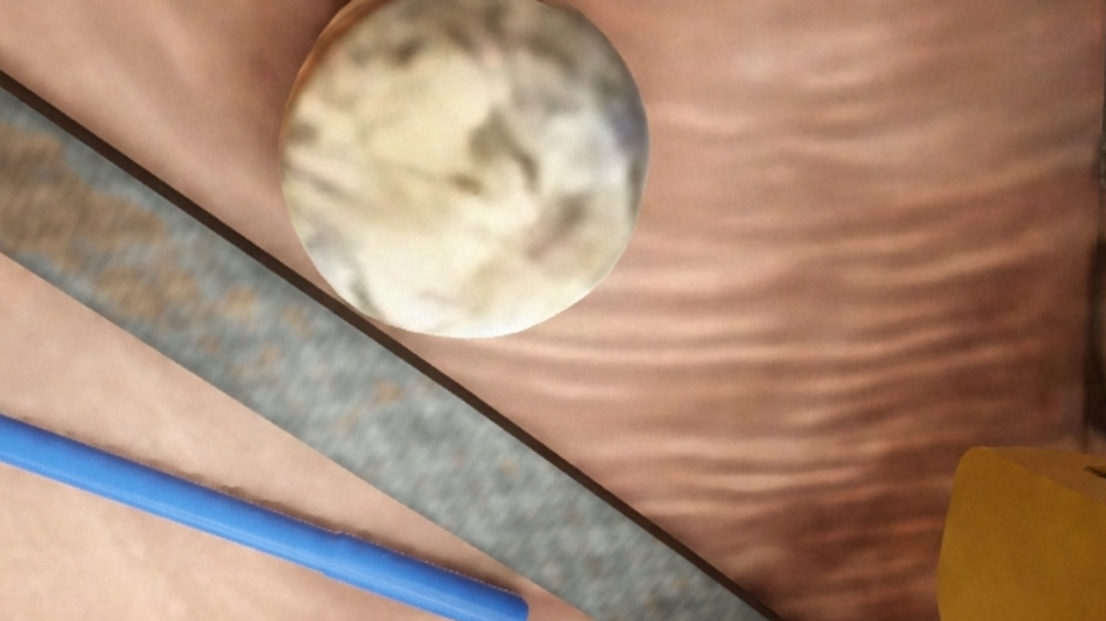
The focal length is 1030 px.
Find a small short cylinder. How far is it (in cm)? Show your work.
Pixel: (432, 173)
Edge pixels: (283, 114), (644, 186)
Size in pixels = √((644 − 283)² + (186 − 114)²) = 368 px
Real size ≈ 5.4 cm
Distance from the camera = focal length × real size ÷ size in pixels = 1030 × 5.4 ÷ 368 = 15.1 cm
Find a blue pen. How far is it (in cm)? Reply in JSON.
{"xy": [92, 461], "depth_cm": 19.1}
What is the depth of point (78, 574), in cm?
20.6
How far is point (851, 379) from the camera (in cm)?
20.7
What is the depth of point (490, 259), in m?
0.151
